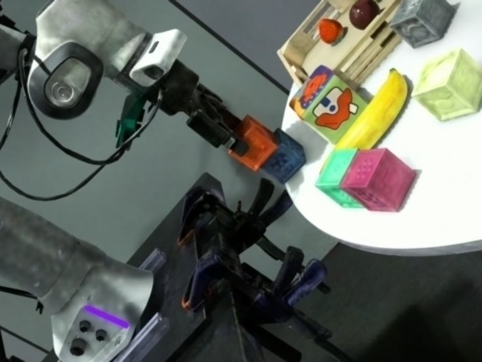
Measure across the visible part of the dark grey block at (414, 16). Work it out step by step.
True size ≈ 7.7 cm
Edges: (397, 8), (444, 32)
Size in the image = √((444 - 397)² + (32 - 8)²) = 53 px
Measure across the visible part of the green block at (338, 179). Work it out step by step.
True size ≈ 7.3 cm
Edges: (336, 150), (340, 205)
Size in the image = √((340 - 336)² + (205 - 150)²) = 55 px
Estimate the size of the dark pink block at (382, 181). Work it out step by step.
True size ≈ 7.4 cm
Edges: (350, 164), (406, 194)
Size in the image = √((406 - 350)² + (194 - 164)²) = 64 px
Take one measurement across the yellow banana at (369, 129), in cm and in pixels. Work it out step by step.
True size ≈ 3.8 cm
Edges: (355, 120), (379, 137)
Size in the image = √((379 - 355)² + (137 - 120)²) = 29 px
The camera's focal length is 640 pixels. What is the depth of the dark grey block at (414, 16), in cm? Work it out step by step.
Depth = focal length · true size / size in the image = 640 · 7.7 / 53 = 93.0 cm
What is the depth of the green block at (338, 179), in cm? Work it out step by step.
Depth = focal length · true size / size in the image = 640 · 7.3 / 55 = 84.9 cm
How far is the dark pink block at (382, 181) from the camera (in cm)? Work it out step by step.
Depth = focal length · true size / size in the image = 640 · 7.4 / 64 = 74.0 cm
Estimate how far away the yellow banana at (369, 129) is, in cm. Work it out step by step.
Depth = focal length · true size / size in the image = 640 · 3.8 / 29 = 83.9 cm
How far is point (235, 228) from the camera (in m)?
1.096
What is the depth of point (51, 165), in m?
1.961
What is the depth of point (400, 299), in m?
1.785
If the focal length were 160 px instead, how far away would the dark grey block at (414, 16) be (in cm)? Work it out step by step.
Depth = focal length · true size / size in the image = 160 · 7.7 / 53 = 23.2 cm
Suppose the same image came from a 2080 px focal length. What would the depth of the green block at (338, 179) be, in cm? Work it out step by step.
Depth = focal length · true size / size in the image = 2080 · 7.3 / 55 = 276.1 cm
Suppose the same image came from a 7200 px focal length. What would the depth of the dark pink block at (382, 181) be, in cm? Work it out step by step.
Depth = focal length · true size / size in the image = 7200 · 7.4 / 64 = 832.5 cm
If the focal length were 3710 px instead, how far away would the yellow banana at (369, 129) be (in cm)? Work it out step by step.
Depth = focal length · true size / size in the image = 3710 · 3.8 / 29 = 486.1 cm
